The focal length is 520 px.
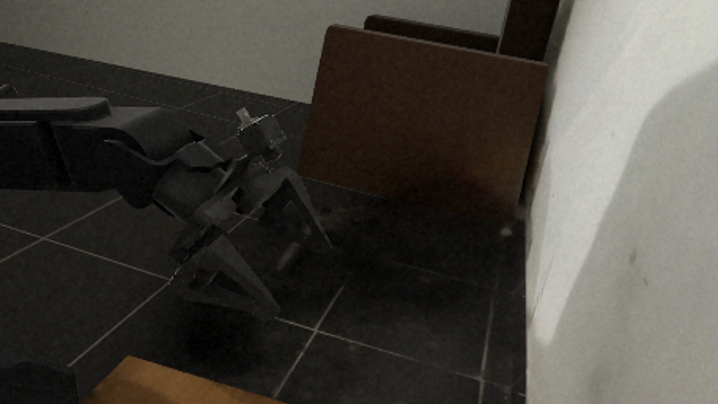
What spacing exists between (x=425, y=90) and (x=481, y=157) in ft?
1.039

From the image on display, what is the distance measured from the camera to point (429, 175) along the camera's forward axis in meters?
1.900

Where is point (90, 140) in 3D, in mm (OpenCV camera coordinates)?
(-224, -51, 448)

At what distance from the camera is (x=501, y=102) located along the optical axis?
1.847m

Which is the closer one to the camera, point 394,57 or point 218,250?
point 218,250

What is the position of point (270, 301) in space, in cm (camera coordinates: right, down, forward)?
(-7.1, 7.9, 41.9)

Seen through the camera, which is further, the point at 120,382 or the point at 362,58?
the point at 362,58

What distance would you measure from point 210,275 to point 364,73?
1.626 meters

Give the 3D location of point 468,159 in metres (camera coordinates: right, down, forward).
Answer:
(0.393, -0.153, 1.871)

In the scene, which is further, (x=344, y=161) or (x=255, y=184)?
(x=344, y=161)

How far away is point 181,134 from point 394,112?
1.507 metres

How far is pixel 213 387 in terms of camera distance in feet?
1.423

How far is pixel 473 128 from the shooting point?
1867 mm

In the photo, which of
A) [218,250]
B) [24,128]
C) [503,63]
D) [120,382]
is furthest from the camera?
[503,63]

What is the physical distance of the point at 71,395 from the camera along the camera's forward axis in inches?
26.22

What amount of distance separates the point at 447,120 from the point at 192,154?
5.033 ft

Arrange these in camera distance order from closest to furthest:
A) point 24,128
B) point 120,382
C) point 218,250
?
point 218,250 < point 120,382 < point 24,128

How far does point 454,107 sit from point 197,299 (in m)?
1.585

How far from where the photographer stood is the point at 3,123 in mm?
471

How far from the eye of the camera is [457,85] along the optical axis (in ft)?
6.161

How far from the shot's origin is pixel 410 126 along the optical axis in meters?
1.913

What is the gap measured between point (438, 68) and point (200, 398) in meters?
1.656

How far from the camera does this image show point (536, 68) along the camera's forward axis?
1831 millimetres
